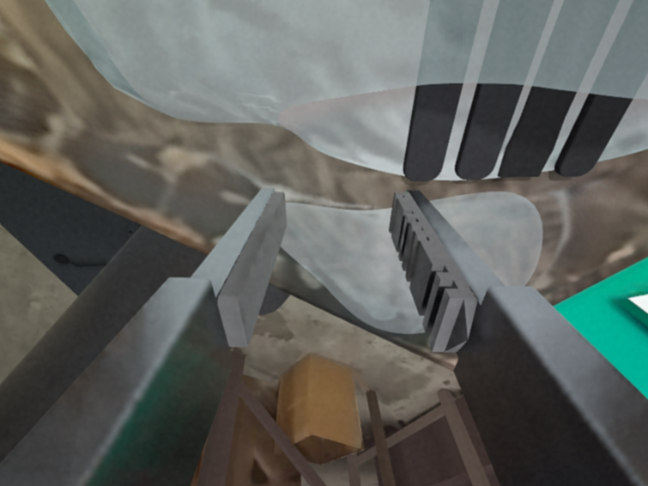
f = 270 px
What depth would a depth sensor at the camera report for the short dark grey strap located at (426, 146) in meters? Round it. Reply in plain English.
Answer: Roughly 0.11 meters from the viewpoint.
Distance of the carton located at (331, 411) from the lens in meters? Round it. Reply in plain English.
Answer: Around 1.41 meters.
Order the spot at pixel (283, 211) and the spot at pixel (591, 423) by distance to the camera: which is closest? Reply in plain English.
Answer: I'd say the spot at pixel (591, 423).
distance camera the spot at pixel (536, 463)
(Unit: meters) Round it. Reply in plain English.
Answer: Maybe 0.03 meters.
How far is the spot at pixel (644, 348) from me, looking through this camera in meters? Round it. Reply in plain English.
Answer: Roughly 0.15 meters.
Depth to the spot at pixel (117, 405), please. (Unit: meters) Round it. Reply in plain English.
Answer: 0.02 meters.
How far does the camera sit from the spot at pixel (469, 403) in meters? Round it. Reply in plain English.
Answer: About 0.04 meters from the camera.
